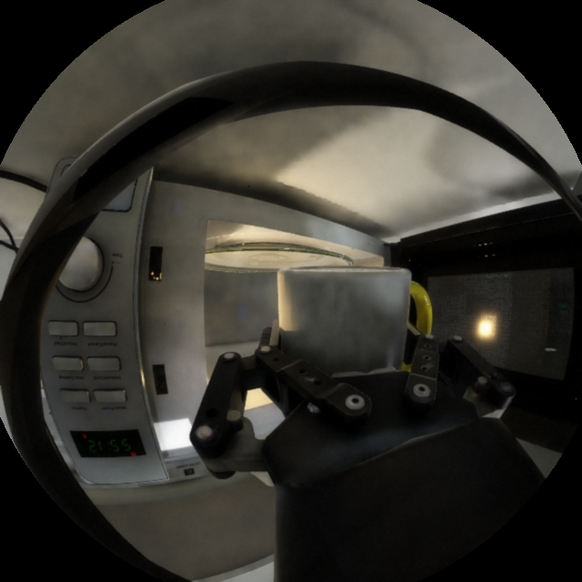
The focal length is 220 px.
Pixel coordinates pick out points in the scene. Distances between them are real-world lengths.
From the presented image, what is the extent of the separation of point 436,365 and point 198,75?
0.575ft

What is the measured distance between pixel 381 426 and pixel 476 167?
199 millimetres

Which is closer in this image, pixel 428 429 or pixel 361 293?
pixel 428 429

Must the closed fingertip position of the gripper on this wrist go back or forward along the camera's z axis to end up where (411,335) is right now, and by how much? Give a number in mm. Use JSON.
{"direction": "back", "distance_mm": 47}

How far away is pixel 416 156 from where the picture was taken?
0.410ft

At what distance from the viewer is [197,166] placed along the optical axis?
150 millimetres

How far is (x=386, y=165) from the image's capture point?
0.145m

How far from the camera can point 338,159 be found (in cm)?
14.6

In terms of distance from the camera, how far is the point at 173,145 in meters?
0.013

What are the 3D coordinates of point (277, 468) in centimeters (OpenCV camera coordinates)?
(-0.4, 5.2, 4.9)

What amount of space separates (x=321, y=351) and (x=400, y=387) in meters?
0.041

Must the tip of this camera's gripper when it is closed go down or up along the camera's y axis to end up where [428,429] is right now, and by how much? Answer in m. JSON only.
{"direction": "down", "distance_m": 0.022}

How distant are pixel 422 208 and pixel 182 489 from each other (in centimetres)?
78.2

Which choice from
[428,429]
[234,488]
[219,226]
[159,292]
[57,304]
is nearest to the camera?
[428,429]

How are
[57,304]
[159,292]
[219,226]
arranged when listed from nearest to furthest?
[57,304]
[159,292]
[219,226]

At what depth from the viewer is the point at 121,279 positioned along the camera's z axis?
0.104 metres

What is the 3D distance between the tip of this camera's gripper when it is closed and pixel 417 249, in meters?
0.204

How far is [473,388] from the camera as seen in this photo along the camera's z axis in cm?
7.1

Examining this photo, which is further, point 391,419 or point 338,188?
point 338,188

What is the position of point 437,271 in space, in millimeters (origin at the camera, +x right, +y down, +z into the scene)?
(205, -27, 257)

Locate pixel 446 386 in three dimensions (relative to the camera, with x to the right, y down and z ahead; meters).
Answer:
(0.200, 0.122, 0.212)

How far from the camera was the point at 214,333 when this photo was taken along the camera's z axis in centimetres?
43.5

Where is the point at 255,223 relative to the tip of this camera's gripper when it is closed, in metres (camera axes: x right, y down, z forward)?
(-0.066, -0.087, 0.027)

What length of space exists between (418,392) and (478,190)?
8.49 inches

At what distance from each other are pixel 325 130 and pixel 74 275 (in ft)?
0.562

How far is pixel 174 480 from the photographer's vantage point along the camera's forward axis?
34.7cm
